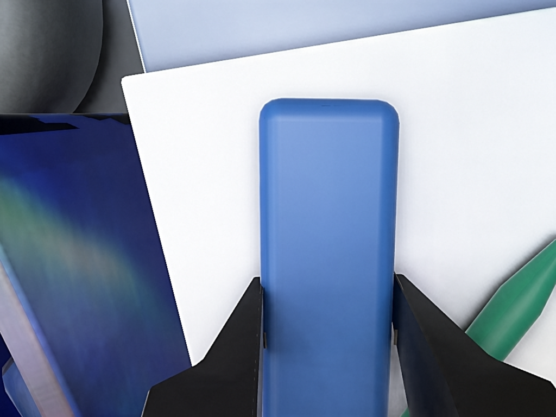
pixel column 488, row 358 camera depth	64 millimetres
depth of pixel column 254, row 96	100 millimetres
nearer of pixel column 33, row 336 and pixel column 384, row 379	pixel column 384, row 379
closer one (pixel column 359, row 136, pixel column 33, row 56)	pixel column 359, row 136
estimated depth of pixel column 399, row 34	98 millimetres
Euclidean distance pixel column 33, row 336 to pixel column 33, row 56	492 millimetres
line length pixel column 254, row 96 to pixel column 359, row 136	29 millimetres
